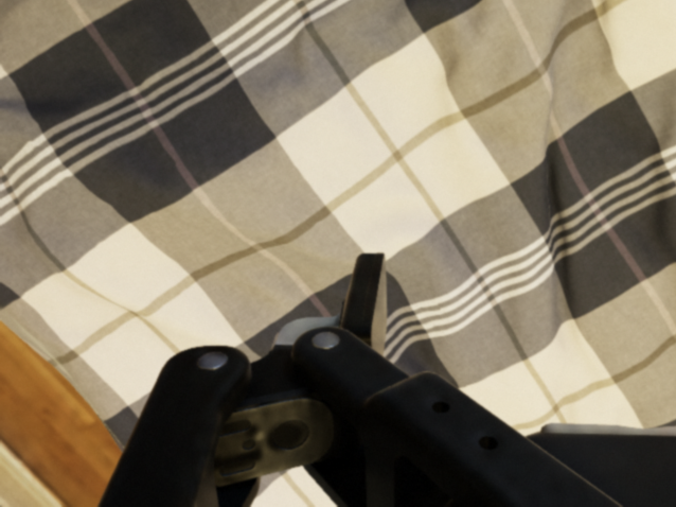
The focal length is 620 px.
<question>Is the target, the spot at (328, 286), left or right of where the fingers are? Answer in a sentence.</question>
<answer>Pretty sure it's left.</answer>
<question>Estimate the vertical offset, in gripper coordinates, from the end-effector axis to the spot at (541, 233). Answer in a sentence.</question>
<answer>The gripper should go 154 millimeters down.</answer>
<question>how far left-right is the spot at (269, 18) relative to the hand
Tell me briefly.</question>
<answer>Around 165 millimeters to the left.</answer>
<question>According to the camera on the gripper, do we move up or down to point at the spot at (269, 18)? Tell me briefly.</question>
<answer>Up in the wrist-cam view.</answer>
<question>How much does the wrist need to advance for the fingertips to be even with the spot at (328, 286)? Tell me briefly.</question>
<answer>370 millimeters from the fingertips.</answer>
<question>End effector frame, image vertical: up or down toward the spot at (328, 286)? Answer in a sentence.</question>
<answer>Go down to aim at the spot at (328, 286).</answer>
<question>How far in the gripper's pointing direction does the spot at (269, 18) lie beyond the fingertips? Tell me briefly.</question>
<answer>Approximately 379 millimeters.</answer>
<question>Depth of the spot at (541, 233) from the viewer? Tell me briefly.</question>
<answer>Maybe 573 millimeters.</answer>
